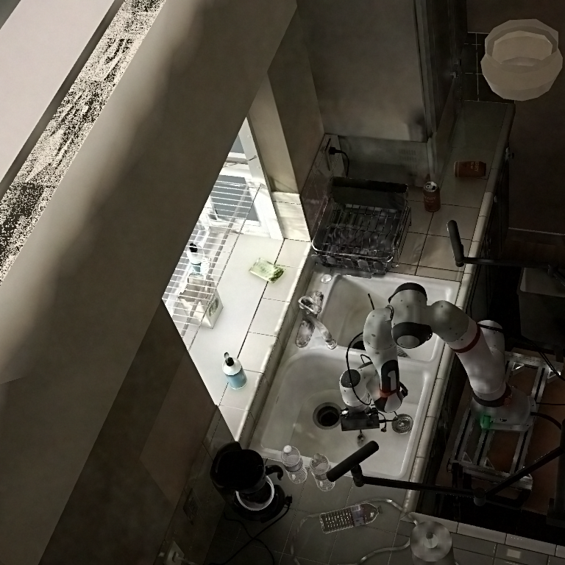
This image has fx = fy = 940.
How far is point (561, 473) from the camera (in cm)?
281.9
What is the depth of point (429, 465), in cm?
331.7
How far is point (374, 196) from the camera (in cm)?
363.0
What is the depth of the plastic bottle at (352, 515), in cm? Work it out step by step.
Real size ≈ 18.9 cm
Opposite edges: (321, 524), (379, 509)
Size in the image = √((379 - 321)² + (524 - 509)²) = 60 px
Distance from the camera = focal length · real size / size in the image = 940 · 18.9 / 60 = 296.1 cm
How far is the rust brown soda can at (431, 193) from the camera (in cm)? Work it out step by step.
Real size ≈ 12.6 cm
Opposite edges: (430, 181), (433, 212)
Size in the image = √((433 - 430)² + (212 - 181)²) = 31 px
Distance from the camera = focal length · real size / size in the image = 940 · 12.6 / 31 = 382.1 cm
